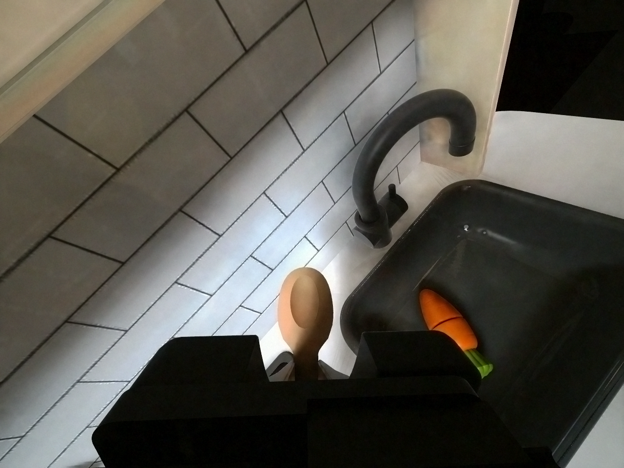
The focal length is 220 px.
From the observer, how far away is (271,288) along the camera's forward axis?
0.243 m

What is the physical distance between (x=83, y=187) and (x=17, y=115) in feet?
0.203

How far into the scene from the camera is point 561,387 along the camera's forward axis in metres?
0.173

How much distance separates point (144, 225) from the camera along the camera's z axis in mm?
139

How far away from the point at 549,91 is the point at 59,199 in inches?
56.46

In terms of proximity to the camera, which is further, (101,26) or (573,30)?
(573,30)

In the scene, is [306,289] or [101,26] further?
[306,289]

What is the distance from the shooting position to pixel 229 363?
4.0 centimetres

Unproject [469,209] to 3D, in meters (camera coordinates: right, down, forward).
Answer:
(0.195, -0.030, 0.271)

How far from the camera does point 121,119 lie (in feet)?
0.359

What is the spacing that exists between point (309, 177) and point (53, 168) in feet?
0.511

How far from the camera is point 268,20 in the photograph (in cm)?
12.6

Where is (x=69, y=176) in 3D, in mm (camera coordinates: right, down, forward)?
(-120, -28, 109)

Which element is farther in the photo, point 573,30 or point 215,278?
point 573,30

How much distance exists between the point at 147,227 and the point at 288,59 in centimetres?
14.2

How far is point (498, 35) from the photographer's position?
0.156 meters

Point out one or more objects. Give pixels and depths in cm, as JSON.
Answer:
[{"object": "tap lever", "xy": [401, 204], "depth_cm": 24.5}, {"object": "tap spout", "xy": [405, 119], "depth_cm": 16.1}, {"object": "wooden spoon", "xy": [306, 316], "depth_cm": 14.3}, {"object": "orange toy carrot", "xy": [435, 309], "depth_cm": 23.3}]

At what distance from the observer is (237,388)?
35 millimetres
